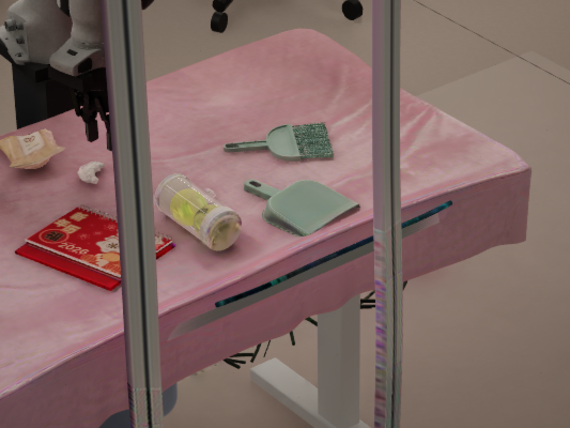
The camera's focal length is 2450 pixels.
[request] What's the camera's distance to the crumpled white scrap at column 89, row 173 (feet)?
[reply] It's 14.4 ft away.
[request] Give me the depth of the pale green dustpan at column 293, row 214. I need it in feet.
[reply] It's roughly 14.0 ft from the lens.
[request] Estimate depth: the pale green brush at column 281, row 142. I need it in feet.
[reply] Around 14.8 ft.
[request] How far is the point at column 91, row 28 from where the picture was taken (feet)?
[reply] The point at column 91, row 28 sits about 13.9 ft away.
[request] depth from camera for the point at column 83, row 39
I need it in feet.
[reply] About 13.9 ft from the camera.
